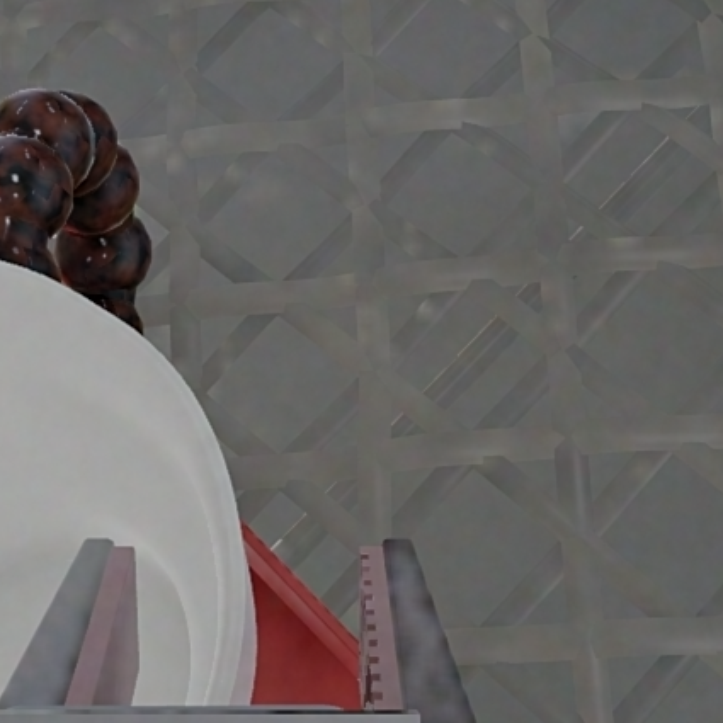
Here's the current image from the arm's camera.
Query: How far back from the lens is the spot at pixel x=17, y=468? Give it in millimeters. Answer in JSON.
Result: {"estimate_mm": 262}
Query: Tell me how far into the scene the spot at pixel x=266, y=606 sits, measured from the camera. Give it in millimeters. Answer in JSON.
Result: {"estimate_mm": 290}
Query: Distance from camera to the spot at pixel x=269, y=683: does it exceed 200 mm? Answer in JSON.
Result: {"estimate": true}
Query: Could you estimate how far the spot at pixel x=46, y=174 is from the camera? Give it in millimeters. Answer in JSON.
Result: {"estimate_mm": 232}
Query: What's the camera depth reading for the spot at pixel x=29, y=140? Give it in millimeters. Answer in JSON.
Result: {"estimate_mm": 235}
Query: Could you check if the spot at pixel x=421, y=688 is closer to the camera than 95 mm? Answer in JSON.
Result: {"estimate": false}
